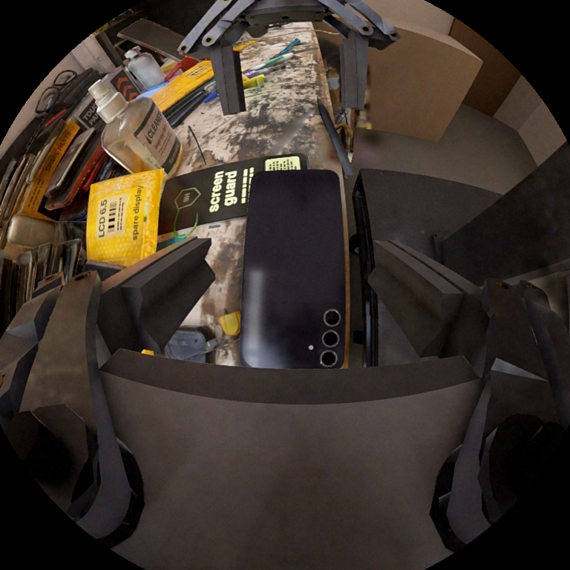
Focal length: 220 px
Depth of the cleaner bottle located at <135, 139> from the viewer? [metres] A rough figure will do. Answer in a sentence. Answer: The cleaner bottle located at <135, 139> appears at a camera distance of 0.13m.
Find the depth of the dark phone located at <311, 273>. [metres] A rough figure will do. Answer in a sentence. Answer: The depth of the dark phone located at <311, 273> is 0.15m.
What distance separates the dark phone located at <311, 273> from the cleaner bottle located at <135, 139>? [metres] A rough figure will do. Answer in a sentence. Answer: As the crow flies, the dark phone located at <311, 273> to the cleaner bottle located at <135, 139> is 0.19m.
Give me the depth of pixel <67, 208>. [metres] A rough figure will do. Answer in a sentence. Answer: From the lens, pixel <67, 208> is about 0.16m away.
I'd like the distance from the camera to pixel <387, 205>. [metres] A rough figure will do. Answer in a sentence. Answer: The z-distance from the camera to pixel <387, 205> is 0.49m.
Give the depth of pixel <154, 341> relative to the camera. [metres] A rough figure will do. Answer in a sentence. Answer: From the viewpoint of this photo, pixel <154, 341> is 0.05m away.
Give me the depth of pixel <207, 183>. [metres] A rough figure will do. Answer in a sentence. Answer: The distance from the camera to pixel <207, 183> is 0.18m.
